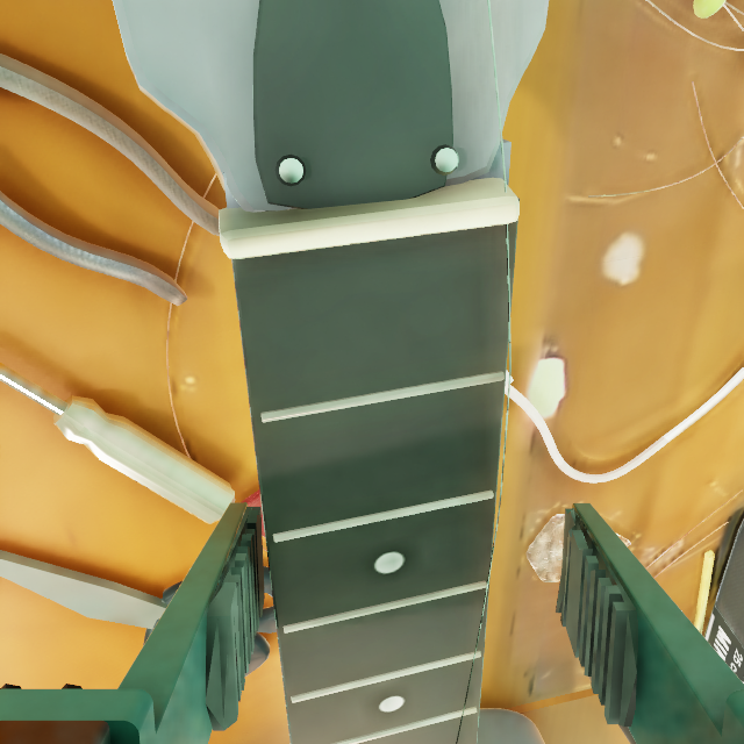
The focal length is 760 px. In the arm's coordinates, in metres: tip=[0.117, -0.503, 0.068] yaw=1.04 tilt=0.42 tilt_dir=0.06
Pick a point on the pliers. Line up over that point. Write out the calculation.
Pliers: at (22, 80)
Going straight down, the gripper lands at: (392, 510)
Error right in the picture ≈ -0.073 m
Error up in the picture ≈ 0.089 m
Picture right, in the arm's axes = (cos(yaw), sin(yaw)) = (cos(1.04), sin(1.04)) = (0.506, 0.862)
Picture up, in the arm's axes = (-sin(yaw), cos(yaw)) = (-0.862, 0.506)
Move = error right × picture right + error up × picture up = -0.073 × (0.506, 0.862) + 0.089 × (-0.862, 0.506) = (-0.114, -0.018) m
New position = tip + move = (0.117, -0.503) + (-0.114, -0.018) = (0.003, -0.521) m
Length of the move = √((-0.114)² + (-0.018)²) = 0.115 m
Lined up already (within 0.02 m)? 0.115 ≥ 0.02, so no
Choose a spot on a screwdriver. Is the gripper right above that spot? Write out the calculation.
Screwdriver: at (164, 472)
Going straight down, the gripper lands at: (392, 510)
Error right in the picture ≈ -0.059 m
Error up in the picture ≈ -0.034 m, ignoring height (the point only appears above the landing spot because of the viewpoint)
Picture right, in the arm's axes = (cos(yaw), sin(yaw)) = (cos(1.04), sin(1.04)) = (0.506, 0.862)
Picture up, in the arm's axes = (-sin(yaw), cos(yaw)) = (-0.862, 0.506)
Move = error right × picture right + error up × picture up = -0.059 × (0.506, 0.862) + (-0.034) × (-0.862, 0.506) = (-0.001, -0.068) m
New position = tip + move = (0.117, -0.503) + (-0.001, -0.068) = (0.116, -0.571) m
Length of the move = √((-0.001)² + (-0.068)²) = 0.068 m
Lined up (within 0.02 m)? 0.068 ≥ 0.02, so no
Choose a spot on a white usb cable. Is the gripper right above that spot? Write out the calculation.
White usb cable: at (703, 408)
Going straight down, the gripper lands at: (392, 510)
Error right in the picture ≈ 0.156 m
Error up in the picture ≈ -0.054 m, ignoring height (the point only appears above the landing spot because of the viewpoint)
Picture right, in the arm's axes = (cos(yaw), sin(yaw)) = (cos(1.04), sin(1.04)) = (0.506, 0.862)
Picture up, in the arm's axes = (-sin(yaw), cos(yaw)) = (-0.862, 0.506)
Move = error right × picture right + error up × picture up = 0.156 × (0.506, 0.862) + (-0.054) × (-0.862, 0.506) = (0.125, 0.107) m
New position = tip + move = (0.117, -0.503) + (0.125, 0.107) = (0.242, -0.396) m
Length of the move = √(0.125² + 0.107²) = 0.165 m
Lined up (within 0.02 m)? 0.165 ≥ 0.02, so no
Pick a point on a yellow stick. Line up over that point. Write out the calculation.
Yellow stick: at (701, 599)
Going straight down, the gripper lands at: (392, 510)
Error right in the picture ≈ 0.190 m
Error up in the picture ≈ -0.181 m
Picture right, in the arm's axes = (cos(yaw), sin(yaw)) = (cos(1.04), sin(1.04)) = (0.506, 0.862)
Picture up, in the arm's axes = (-sin(yaw), cos(yaw)) = (-0.862, 0.506)
Move = error right × picture right + error up × picture up = 0.190 × (0.506, 0.862) + (-0.181) × (-0.862, 0.506) = (0.252, 0.072) m
New position = tip + move = (0.117, -0.503) + (0.252, 0.072) = (0.369, -0.431) m
Length of the move = √(0.252² + 0.072²) = 0.262 m
Lined up already (within 0.02 m)? 0.262 ≥ 0.02, so no
